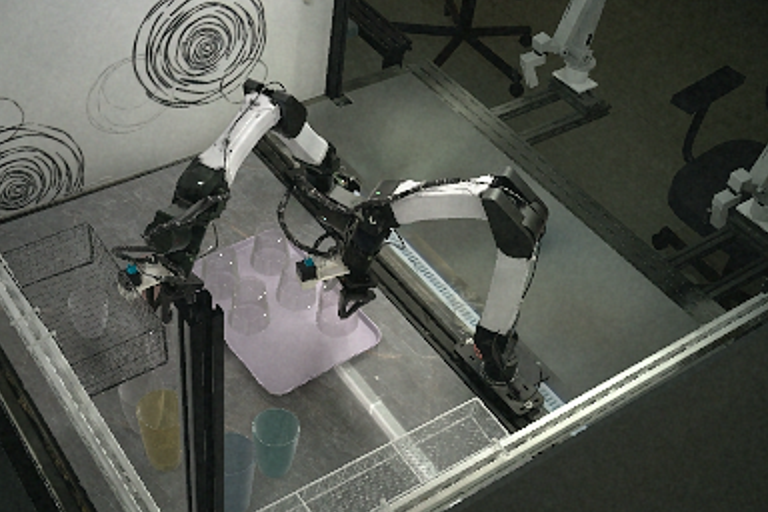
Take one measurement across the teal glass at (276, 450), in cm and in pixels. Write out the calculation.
True size ≈ 12.1 cm
Edge pixels: (276, 408), (276, 478)
Apparent size = 478 − 408 = 70 px
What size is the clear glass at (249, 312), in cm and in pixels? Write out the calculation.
True size ≈ 11.6 cm
Edge pixels: (249, 276), (249, 335)
Apparent size = 335 − 276 = 59 px
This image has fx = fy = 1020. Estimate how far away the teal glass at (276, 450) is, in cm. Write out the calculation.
Distance from the camera = focal length × true size / apparent size = 1020 × 12.1 / 70 = 176.3 cm
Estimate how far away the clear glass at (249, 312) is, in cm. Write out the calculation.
Distance from the camera = focal length × true size / apparent size = 1020 × 11.6 / 59 = 200.5 cm
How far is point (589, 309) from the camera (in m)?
2.115
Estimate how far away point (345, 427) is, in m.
1.854
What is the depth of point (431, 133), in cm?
248.0
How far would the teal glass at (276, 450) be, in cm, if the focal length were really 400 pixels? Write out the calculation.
Distance from the camera = focal length × true size / apparent size = 400 × 12.1 / 70 = 69.1 cm
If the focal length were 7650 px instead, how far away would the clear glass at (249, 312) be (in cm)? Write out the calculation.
Distance from the camera = focal length × true size / apparent size = 7650 × 11.6 / 59 = 1504.1 cm
